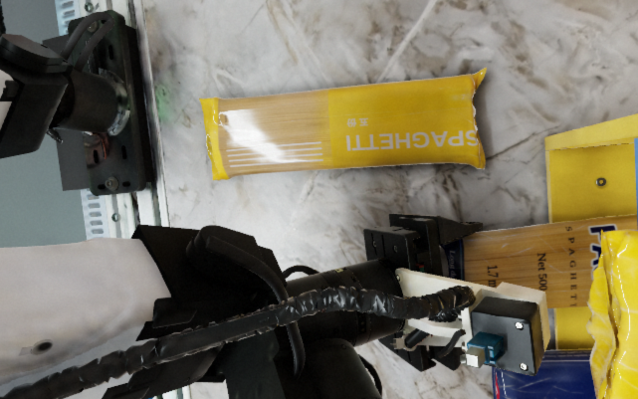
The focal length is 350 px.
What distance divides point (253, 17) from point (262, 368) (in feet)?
1.106

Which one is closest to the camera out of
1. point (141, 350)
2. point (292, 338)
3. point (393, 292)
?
point (141, 350)

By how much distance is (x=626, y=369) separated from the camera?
0.149 metres

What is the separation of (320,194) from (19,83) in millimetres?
254

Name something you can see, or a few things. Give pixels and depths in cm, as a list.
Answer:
- yellow spaghetti bag [259,141]: 34.6 cm

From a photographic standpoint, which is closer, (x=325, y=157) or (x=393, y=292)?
(x=393, y=292)

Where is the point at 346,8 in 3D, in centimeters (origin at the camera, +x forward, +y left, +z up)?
(33.6, -2.8, 18.9)

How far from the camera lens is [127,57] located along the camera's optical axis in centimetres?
39.1

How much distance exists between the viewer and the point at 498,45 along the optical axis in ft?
0.987

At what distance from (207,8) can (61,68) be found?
6.13 inches

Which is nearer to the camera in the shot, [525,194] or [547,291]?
[547,291]

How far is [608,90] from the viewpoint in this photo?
28.0cm

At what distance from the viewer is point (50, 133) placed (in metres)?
0.426

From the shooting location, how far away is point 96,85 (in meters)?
0.357

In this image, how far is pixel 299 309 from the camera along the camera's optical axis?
0.464ft

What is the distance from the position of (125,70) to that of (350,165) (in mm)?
271

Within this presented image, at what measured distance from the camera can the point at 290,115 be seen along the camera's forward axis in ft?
1.100

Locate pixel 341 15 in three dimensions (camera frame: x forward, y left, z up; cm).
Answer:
(33.8, -2.3, 18.3)
